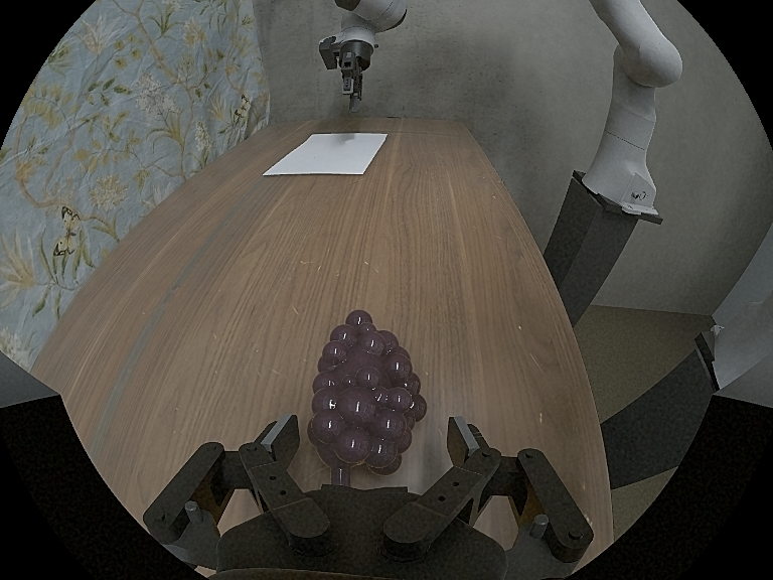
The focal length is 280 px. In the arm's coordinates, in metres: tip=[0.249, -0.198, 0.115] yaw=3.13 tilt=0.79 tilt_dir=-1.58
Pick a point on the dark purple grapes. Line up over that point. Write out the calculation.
Dark purple grapes: pixel (348, 387)
Where the gripper would land: (375, 443)
Offset right in the image: about -0.013 m
Offset up in the image: about 0.022 m
Image right, in the arm's axes = (cos(yaw), sin(yaw)) = (cos(3.13), sin(3.13)) = (-1.000, 0.012)
Image up, in the arm's axes = (-sin(yaw), cos(yaw)) = (-0.012, -1.000)
Move = offset right * image right + offset up * image up = -0.013 * (-1.000, 0.012) + 0.022 * (-0.012, -1.000) = (0.013, -0.022) m
Target = tip + move = (0.249, -0.198) + (0.013, -0.022) = (0.262, -0.220) m
Length of the move = sqrt(0.013^2 + (-0.022)^2) = 0.026 m
Lined up to begin with (within 0.02 m)? 0.026 >= 0.02, so no
